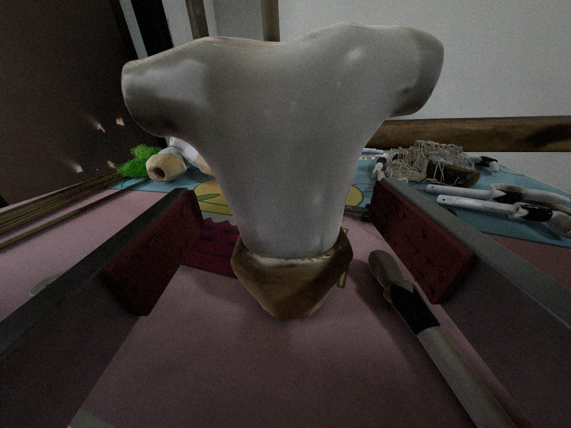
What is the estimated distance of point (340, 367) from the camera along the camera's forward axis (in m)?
0.073

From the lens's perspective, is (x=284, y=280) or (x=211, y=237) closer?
(x=284, y=280)

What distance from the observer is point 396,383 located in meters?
0.068

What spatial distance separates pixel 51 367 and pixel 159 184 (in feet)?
0.922

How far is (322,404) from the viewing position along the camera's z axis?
6.4 centimetres

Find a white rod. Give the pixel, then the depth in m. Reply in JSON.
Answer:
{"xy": [515, 211], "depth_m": 0.142}

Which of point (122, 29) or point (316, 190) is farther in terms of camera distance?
point (122, 29)

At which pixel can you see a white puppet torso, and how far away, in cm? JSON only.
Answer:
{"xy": [327, 79], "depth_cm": 3.7}

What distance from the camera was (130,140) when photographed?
47.3cm

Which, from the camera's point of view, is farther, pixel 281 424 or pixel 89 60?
pixel 89 60

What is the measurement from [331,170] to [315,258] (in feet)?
0.102

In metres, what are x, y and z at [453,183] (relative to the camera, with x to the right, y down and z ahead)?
(0.183, -0.034, 0.200)

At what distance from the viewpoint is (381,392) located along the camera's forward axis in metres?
0.066

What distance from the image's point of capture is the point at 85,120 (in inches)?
17.94

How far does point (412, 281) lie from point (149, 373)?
0.133 meters

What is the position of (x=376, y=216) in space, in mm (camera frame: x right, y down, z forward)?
(34, 1, 70)

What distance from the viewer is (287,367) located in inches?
2.91

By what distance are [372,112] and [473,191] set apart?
0.669 ft

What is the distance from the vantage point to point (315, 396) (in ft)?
0.217
